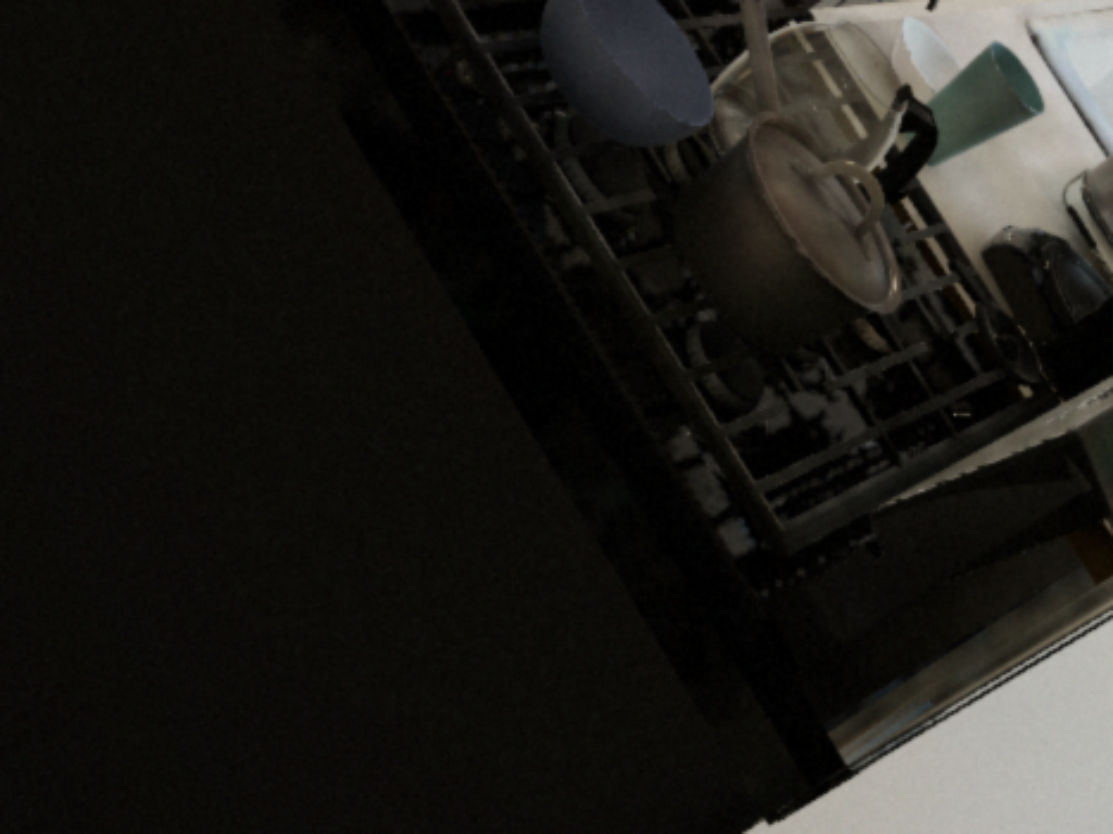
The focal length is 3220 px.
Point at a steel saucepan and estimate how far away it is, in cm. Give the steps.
Location: (771, 295)
Edge pixels: (699, 176), (812, 342)
Size in pixels = sqrt((812 - 699)**2 + (342 - 176)**2) = 201 px
Physical size ~ 16.3 cm
Distance from the camera = focal length * physical size / size in pixels = 3220 * 16.3 / 201 = 261.1 cm
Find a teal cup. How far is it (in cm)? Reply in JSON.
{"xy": [995, 81], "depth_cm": 325.4}
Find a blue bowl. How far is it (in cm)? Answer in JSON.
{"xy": [581, 41], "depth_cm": 255.0}
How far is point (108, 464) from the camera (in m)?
2.570
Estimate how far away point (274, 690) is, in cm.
252.3
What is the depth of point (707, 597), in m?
2.366
